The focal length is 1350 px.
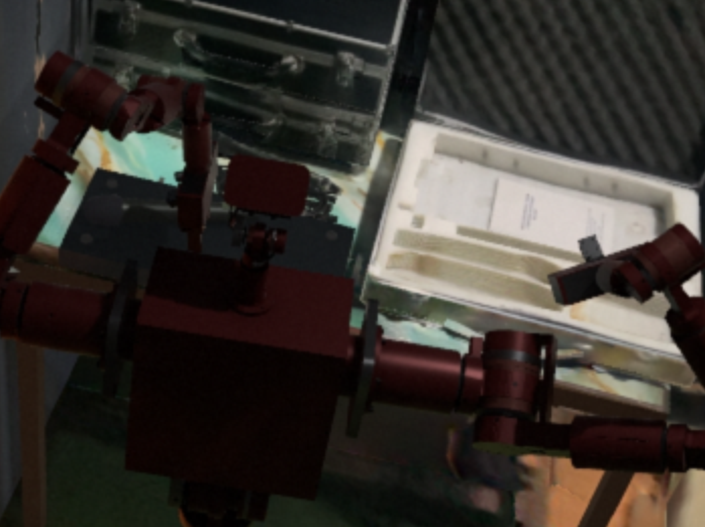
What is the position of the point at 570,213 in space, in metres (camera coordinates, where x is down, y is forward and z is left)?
(-0.100, 2.676, -0.430)

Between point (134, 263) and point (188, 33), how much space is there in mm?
755

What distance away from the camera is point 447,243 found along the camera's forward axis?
2.511m

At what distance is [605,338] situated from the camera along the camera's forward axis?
93.97 inches

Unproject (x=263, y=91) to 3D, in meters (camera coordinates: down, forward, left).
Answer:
(-0.331, 2.587, 0.171)

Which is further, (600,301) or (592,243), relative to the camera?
(600,301)

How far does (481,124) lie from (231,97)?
1.661 ft

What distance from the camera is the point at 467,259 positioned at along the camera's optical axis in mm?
2527

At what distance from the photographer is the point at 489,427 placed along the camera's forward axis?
1.886 metres

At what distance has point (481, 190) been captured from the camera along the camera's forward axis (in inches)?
105.76

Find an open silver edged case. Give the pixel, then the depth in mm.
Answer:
[665, 7], 2561 mm

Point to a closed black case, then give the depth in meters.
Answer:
[320, 27], 2.486 meters

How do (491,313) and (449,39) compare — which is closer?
(491,313)

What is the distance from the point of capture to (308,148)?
8.759ft

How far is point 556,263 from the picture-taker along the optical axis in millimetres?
2497

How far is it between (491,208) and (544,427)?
33.33 inches

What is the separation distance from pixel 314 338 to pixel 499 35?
1029 mm

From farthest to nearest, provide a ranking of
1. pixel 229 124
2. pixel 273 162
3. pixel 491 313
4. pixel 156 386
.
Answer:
pixel 229 124 → pixel 491 313 → pixel 156 386 → pixel 273 162

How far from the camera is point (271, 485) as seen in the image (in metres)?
1.978
